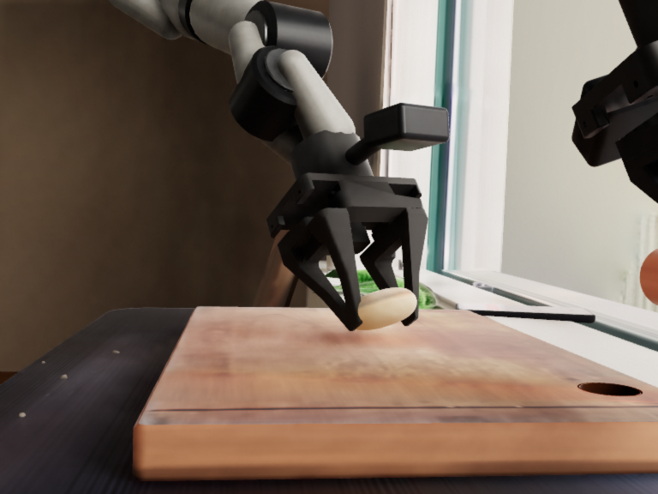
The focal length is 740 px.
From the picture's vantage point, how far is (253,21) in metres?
0.59

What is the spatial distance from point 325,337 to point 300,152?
137mm

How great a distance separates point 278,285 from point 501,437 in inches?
70.85

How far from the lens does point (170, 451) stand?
296mm

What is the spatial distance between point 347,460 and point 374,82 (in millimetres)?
1622

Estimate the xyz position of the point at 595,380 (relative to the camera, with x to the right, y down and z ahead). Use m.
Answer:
(0.145, 0.073, 0.406)

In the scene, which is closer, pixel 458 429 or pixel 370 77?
pixel 458 429

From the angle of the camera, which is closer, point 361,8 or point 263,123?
point 263,123

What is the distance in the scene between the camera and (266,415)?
1.035 feet

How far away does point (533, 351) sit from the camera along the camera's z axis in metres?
0.49

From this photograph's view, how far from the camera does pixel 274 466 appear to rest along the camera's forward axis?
0.30 metres

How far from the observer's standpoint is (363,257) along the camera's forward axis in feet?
1.88

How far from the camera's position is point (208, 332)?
0.54 m

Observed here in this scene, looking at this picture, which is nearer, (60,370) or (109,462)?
(109,462)

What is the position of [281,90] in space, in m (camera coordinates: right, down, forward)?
(-0.035, -0.114, 0.545)

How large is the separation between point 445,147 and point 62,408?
1289 millimetres

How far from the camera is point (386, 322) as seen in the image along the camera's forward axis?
500 mm
